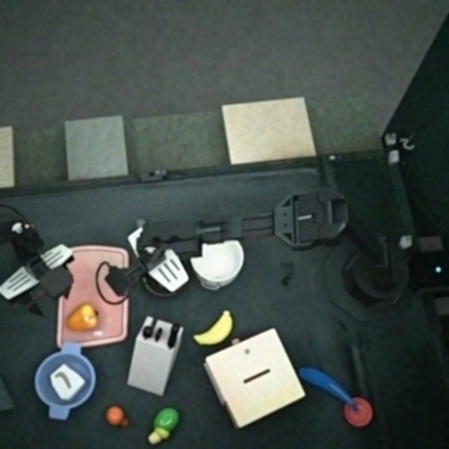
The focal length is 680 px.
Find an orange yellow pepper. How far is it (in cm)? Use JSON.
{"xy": [81, 315], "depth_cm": 142.4}
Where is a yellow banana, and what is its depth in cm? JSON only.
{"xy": [219, 333], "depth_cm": 144.5}
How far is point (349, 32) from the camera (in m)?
2.736
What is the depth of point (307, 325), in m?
1.492
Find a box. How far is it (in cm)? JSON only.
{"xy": [259, 382], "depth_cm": 135.5}
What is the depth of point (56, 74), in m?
2.585
